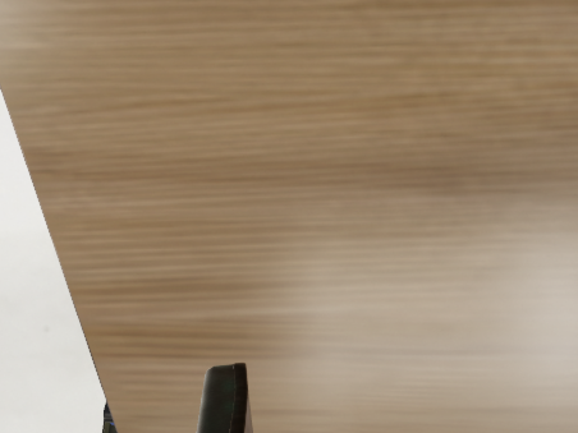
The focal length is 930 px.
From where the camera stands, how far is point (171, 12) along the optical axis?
29.7 cm

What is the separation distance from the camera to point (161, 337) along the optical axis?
382 mm

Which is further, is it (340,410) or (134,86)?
(340,410)

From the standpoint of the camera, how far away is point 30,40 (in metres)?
0.311

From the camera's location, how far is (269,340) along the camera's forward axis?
0.374 m

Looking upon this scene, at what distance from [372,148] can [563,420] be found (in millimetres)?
147

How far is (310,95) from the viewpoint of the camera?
1.008ft

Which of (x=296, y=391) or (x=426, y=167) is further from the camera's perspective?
(x=296, y=391)

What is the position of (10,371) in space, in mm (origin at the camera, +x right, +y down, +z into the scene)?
(-429, 238, 1464)

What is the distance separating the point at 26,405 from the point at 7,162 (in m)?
0.465

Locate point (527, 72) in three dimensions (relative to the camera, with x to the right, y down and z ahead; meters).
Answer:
(0.075, -0.045, 0.291)

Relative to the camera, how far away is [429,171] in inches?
12.50

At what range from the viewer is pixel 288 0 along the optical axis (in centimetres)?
28.9

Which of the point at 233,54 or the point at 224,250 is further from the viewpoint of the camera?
the point at 224,250

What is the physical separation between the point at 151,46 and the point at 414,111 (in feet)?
0.291

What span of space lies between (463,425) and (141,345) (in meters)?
0.137

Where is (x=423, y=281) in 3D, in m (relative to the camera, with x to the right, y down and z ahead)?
(0.050, 0.024, 0.345)

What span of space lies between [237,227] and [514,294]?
0.105m

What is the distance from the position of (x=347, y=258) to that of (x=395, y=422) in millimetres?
87

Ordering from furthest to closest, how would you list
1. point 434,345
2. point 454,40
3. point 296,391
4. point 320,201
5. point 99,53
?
point 296,391 > point 434,345 > point 320,201 > point 99,53 > point 454,40

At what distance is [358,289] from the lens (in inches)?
13.87

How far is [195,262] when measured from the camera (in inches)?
14.03

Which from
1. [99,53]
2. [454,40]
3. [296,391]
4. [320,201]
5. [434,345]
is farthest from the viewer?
[296,391]
